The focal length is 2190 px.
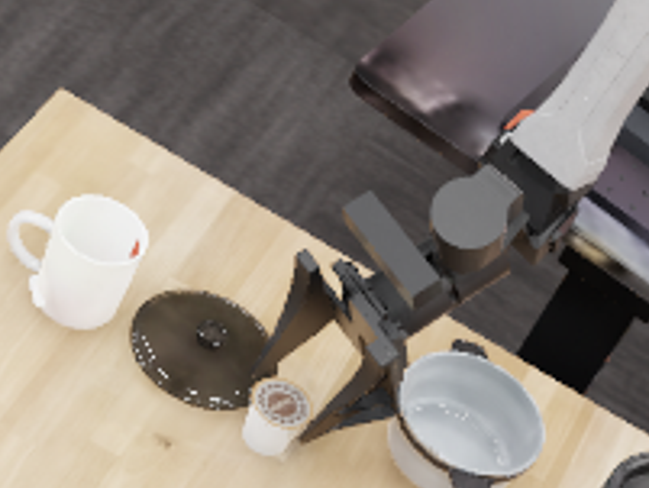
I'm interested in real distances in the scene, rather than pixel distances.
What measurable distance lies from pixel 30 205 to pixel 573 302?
0.512 m

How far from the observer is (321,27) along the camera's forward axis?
10.766 feet

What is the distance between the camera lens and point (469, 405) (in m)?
1.804

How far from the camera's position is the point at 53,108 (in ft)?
6.205

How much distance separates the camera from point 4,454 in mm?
1619

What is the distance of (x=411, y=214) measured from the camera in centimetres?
306.2

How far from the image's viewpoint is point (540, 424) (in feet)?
5.749

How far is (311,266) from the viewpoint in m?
1.641

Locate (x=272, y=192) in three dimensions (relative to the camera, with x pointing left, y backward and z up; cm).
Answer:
(7.0, -299.4, 7.0)

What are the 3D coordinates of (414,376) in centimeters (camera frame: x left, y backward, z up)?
(-7.3, -176.2, -10.7)

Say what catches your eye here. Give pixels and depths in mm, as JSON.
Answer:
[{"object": "pot", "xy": [469, 434], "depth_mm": 1795}, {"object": "white cup", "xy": [82, 273], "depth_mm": 1678}]

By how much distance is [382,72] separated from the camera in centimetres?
193.8

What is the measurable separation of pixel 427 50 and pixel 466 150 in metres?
0.126
